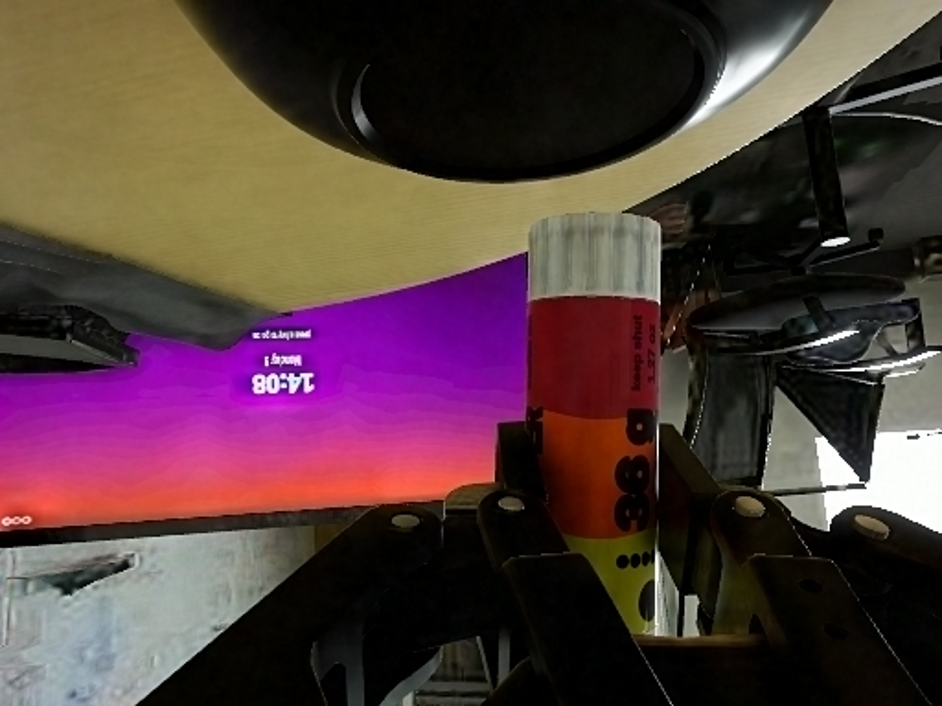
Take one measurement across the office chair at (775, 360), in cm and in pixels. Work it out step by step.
True span ≈ 67.9 cm
Edge pixels: (682, 430), (890, 276)
Span in the image = √((890 - 682)² + (430 - 276)²) = 259 px
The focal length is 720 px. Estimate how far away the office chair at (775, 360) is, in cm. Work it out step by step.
Distance = focal length · true span / span in the image = 720 · 67.9 / 259 = 188.8 cm
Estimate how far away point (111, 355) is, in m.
0.573
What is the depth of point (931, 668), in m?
0.116
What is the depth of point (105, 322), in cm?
55.5
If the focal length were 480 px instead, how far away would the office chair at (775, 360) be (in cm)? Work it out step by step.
Distance = focal length · true span / span in the image = 480 · 67.9 / 259 = 125.8 cm
